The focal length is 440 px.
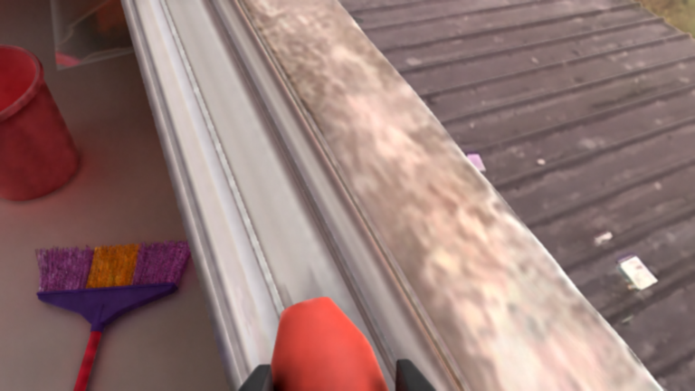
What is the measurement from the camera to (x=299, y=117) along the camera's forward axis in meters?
0.244

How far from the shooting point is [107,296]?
0.994 meters

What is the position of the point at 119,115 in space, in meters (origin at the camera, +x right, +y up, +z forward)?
(-0.728, 0.255, 1.392)

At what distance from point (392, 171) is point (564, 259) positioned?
1688 mm

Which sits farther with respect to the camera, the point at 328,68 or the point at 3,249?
the point at 3,249

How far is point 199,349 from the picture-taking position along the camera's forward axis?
954 mm

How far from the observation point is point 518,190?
1886mm

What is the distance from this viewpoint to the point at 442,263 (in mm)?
192

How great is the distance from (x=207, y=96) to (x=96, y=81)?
1505 millimetres

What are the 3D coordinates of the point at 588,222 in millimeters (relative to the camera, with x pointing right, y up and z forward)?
(1000, -111, 1810)

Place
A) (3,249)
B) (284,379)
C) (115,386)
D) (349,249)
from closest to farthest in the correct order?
(284,379)
(349,249)
(115,386)
(3,249)

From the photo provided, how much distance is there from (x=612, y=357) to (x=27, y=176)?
132.5 cm

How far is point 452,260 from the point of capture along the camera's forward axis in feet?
0.634

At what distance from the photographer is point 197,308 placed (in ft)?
3.315

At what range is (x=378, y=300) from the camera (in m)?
0.179

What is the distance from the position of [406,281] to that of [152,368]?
92.6 centimetres

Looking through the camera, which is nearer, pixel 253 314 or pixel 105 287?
pixel 253 314

